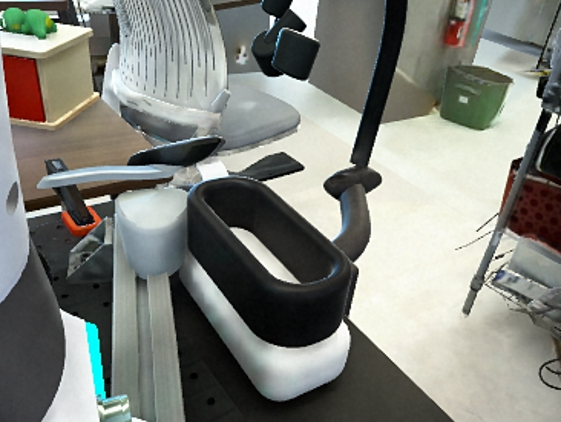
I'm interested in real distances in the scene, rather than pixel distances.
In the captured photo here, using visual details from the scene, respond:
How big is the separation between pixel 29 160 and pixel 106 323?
0.369 metres

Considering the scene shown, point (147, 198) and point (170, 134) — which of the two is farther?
point (170, 134)

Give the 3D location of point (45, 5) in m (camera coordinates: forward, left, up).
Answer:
(0.874, 0.383, 0.333)

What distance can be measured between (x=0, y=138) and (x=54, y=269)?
0.342 meters

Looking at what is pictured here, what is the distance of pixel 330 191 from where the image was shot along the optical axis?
1.943 feet

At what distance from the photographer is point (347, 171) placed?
61.4 centimetres

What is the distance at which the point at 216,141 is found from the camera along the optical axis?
432 mm

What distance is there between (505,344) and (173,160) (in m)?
1.372

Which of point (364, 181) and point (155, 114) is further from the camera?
point (155, 114)

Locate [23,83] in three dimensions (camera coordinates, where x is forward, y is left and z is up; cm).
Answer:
(72.7, 35.0, 17.3)

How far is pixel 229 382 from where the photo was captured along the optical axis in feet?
1.212

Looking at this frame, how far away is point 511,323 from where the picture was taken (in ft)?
5.161

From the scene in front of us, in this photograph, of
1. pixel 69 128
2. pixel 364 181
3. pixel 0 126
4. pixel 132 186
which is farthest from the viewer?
pixel 69 128

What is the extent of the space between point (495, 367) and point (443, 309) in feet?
0.808

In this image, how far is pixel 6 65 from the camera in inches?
28.22

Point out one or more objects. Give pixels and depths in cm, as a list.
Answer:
- green toy (36, 25): 74.0 cm
- wooden chest (52, 52): 72.0 cm

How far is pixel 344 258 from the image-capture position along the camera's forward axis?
0.341 metres

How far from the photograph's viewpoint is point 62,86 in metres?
0.767
